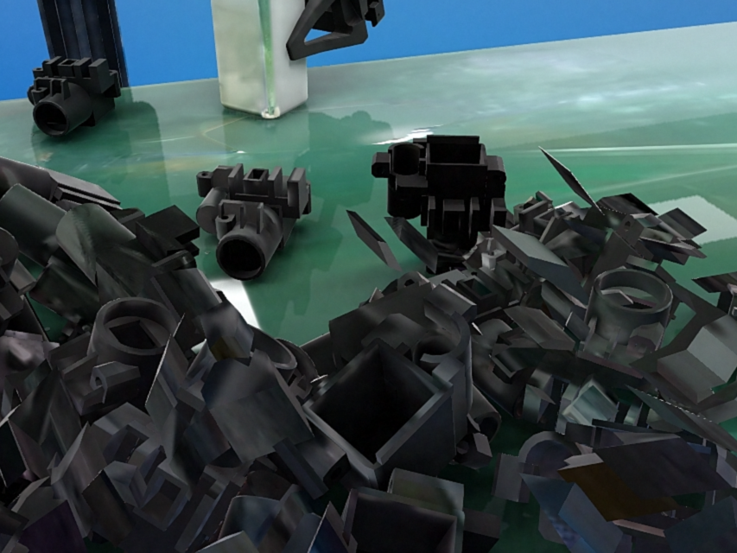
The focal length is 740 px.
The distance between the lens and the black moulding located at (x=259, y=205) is 37 cm.
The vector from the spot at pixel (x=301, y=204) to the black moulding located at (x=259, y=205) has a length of 3 cm.
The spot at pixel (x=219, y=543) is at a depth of 17 cm.
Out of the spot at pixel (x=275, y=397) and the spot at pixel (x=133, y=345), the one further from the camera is the spot at pixel (x=133, y=345).
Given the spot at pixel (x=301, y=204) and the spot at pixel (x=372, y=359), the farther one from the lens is the spot at pixel (x=301, y=204).
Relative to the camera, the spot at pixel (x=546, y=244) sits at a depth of 32 cm.
